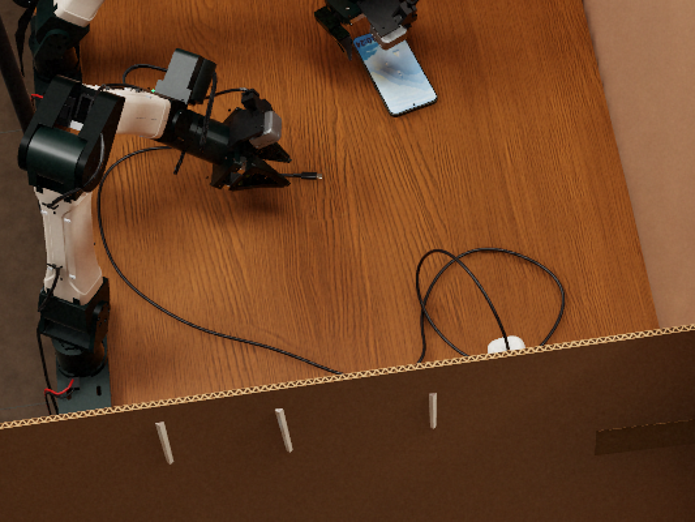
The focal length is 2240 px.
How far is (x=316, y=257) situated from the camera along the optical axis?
3.105 m

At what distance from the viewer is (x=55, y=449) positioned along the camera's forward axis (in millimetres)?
2093

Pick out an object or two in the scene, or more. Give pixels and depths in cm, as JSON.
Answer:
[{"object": "phone", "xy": [408, 77], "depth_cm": 326.2}]

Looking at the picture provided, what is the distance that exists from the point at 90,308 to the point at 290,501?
2.402ft

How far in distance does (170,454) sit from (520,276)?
1040 millimetres

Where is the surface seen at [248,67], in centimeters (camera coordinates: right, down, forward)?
(-14.6, -28.6, 330.1)

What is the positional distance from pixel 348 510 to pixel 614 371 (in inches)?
12.99

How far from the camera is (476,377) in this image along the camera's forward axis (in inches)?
82.15

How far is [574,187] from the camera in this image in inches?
123.89

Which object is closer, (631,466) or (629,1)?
(631,466)

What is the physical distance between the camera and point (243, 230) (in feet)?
10.293

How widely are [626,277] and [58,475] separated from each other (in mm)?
1150

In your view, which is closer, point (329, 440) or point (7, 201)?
point (329, 440)

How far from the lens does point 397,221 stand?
3.131 m

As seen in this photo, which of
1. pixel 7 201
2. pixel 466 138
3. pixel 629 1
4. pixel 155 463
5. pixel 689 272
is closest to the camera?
pixel 155 463

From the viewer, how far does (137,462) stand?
213.2 cm

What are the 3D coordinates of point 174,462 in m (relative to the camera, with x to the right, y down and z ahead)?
(-0.166, 0.193, 2.141)

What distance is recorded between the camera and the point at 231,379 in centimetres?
300.2
